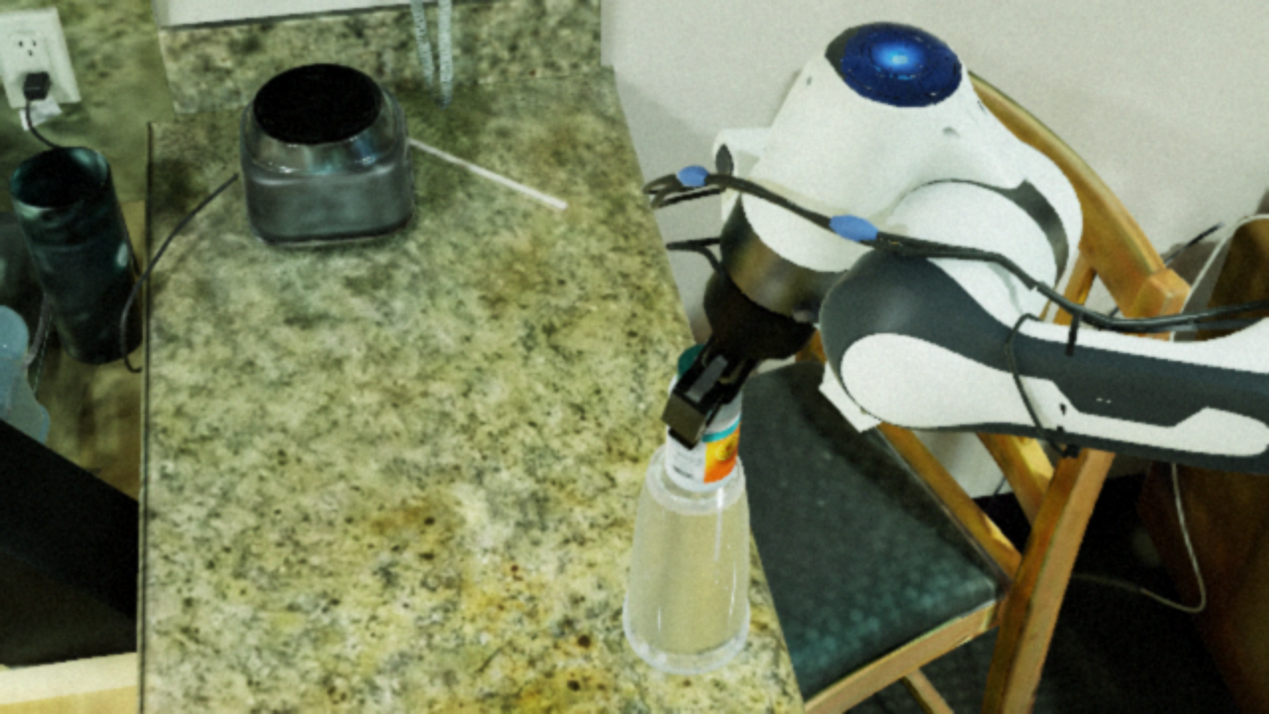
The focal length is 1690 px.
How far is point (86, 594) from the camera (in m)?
1.355
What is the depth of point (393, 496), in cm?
142.9
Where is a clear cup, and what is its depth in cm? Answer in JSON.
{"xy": [681, 532], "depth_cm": 120.0}
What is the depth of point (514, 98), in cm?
182.2
